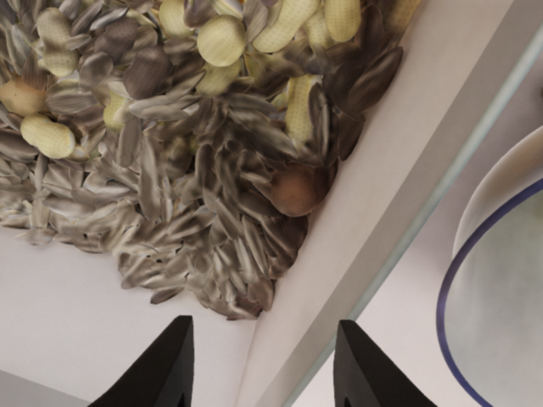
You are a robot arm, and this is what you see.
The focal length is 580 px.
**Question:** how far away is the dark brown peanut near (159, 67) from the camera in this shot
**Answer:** Approximately 187 mm.

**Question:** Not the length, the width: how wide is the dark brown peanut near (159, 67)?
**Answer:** My estimate is 11 mm.

